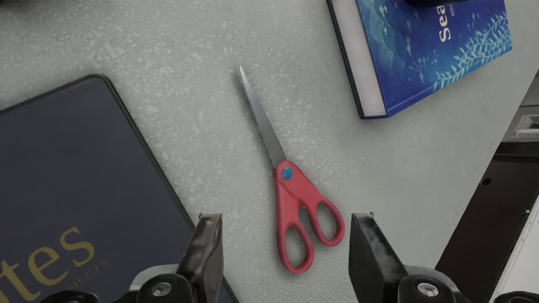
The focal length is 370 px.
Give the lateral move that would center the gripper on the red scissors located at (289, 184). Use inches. 0.4 in to the right
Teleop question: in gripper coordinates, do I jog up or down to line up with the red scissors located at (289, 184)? down
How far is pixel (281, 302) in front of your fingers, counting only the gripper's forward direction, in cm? about 14.4 cm
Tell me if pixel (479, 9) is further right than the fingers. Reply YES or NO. YES
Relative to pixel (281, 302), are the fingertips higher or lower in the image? higher
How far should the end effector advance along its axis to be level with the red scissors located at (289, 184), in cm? about 16.2 cm
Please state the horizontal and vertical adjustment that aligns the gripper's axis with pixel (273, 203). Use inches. 0.1 in to the left; 2.3 in down
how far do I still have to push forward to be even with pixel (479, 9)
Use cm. about 30.5 cm
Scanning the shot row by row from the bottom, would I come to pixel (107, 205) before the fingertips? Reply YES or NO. NO
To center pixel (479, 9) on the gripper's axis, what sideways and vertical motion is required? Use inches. 8.7 in to the right; 4.1 in up
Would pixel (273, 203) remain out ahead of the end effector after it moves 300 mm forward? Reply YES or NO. NO
